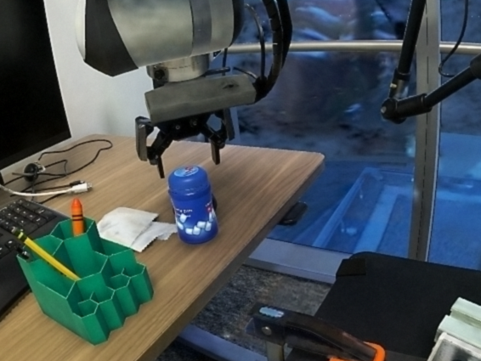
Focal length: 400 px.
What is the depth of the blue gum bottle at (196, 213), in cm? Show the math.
Real size ≈ 5.3 cm
Edge pixels: (175, 218), (213, 210)
Size in pixels = √((213 − 175)² + (218 − 210)²) = 39 px
Distance from the camera = focal length × real size ÷ size in pixels = 400 × 5.3 ÷ 39 = 54.4 cm
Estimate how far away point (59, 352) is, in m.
0.361
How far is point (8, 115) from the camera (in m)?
0.645
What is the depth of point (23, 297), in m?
0.447
